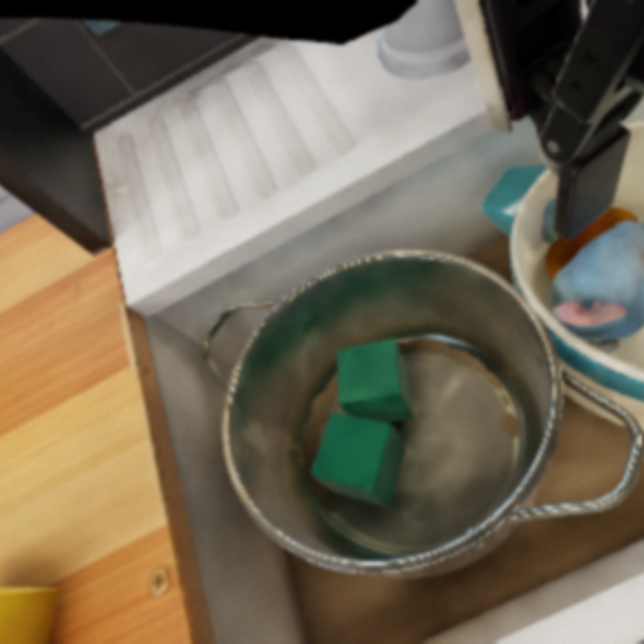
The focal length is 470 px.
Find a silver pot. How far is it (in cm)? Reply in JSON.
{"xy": [484, 495], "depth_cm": 20.1}
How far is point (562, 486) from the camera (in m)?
0.19
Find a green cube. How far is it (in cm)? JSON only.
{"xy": [367, 461], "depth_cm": 19.4}
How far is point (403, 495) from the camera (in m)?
0.21
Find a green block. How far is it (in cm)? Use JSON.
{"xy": [381, 374], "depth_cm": 21.4}
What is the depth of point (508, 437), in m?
0.21
